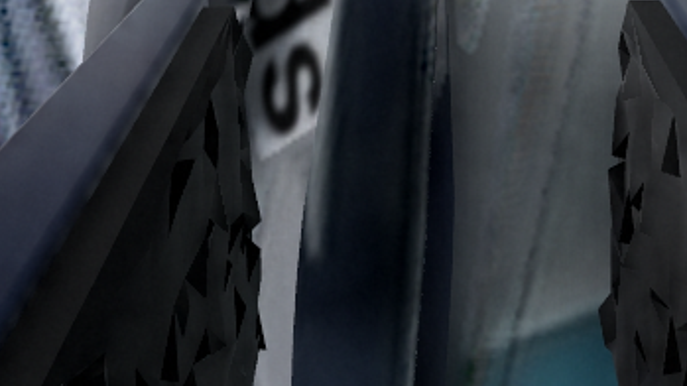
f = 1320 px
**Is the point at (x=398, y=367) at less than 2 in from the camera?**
nope

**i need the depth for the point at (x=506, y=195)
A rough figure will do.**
~4 in

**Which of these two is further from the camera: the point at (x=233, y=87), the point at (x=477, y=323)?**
the point at (x=477, y=323)

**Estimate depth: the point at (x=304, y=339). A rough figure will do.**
~4 in

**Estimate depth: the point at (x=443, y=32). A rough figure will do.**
~4 in

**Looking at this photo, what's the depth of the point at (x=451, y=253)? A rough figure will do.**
~4 in

